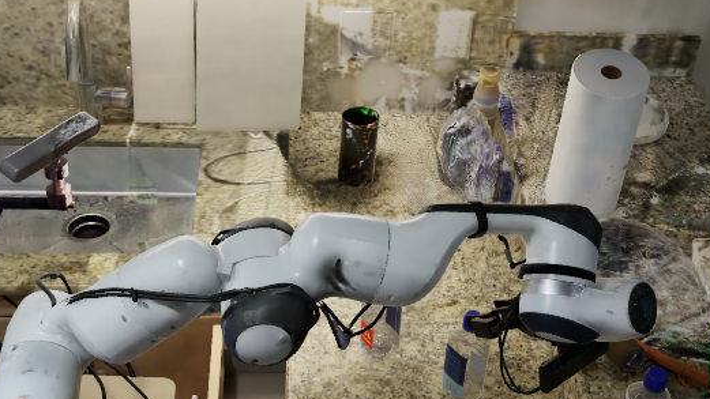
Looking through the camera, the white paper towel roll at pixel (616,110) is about 1.9 m away.
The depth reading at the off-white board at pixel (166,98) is 2.4 m.
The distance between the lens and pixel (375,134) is 2.2 m.
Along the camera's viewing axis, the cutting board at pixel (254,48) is 2.3 m out.
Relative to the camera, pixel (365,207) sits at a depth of 2.2 m.
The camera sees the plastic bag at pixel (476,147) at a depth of 2.2 m.
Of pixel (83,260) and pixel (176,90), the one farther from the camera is pixel (176,90).
